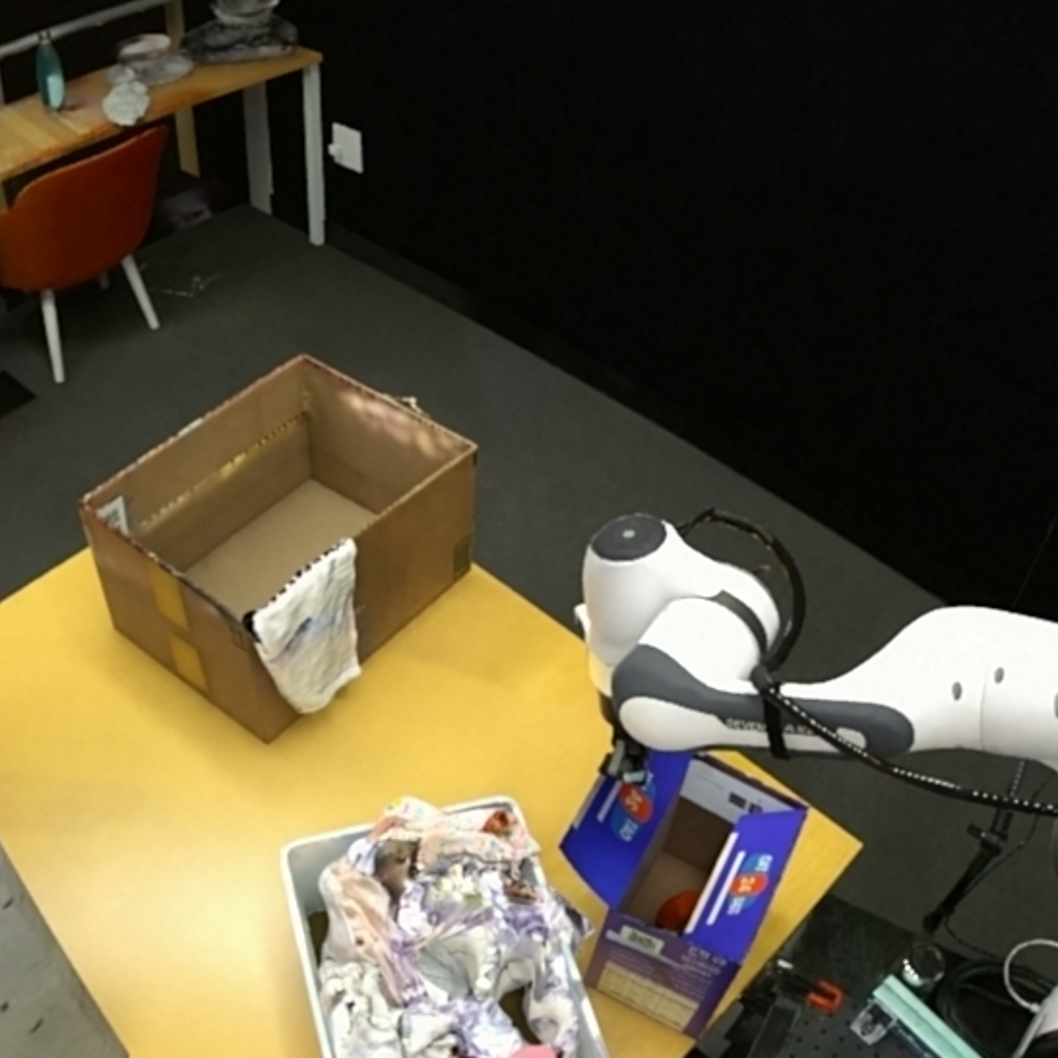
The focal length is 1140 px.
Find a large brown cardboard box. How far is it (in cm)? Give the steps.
Pixel: (181, 564)
Opposite edges: (141, 651), (420, 410)
Apparent span = sqrt((420 - 141)^2 + (651 - 410)^2) = 369 px
Real span ≈ 55.6 cm
Depth = focal length * real span / apparent span = 1140 * 55.6 / 369 = 171.8 cm
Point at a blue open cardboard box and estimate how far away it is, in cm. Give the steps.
Pixel: (723, 832)
Opposite edges: (605, 995), (722, 761)
Apparent span = sqrt((722 - 605)^2 + (995 - 761)^2) = 262 px
Real span ≈ 32.3 cm
Depth = focal length * real span / apparent span = 1140 * 32.3 / 262 = 140.5 cm
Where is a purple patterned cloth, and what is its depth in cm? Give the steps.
Pixel: (458, 913)
Opposite edges: (387, 921), (571, 997)
Apparent span = sqrt((571 - 387)^2 + (997 - 921)^2) = 199 px
Real span ≈ 22.4 cm
Depth = focal length * real span / apparent span = 1140 * 22.4 / 199 = 128.3 cm
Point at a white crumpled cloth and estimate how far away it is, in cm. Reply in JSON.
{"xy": [353, 1010], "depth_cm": 118.7}
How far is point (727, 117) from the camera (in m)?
2.520
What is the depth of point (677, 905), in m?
1.383
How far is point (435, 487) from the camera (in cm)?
160.6
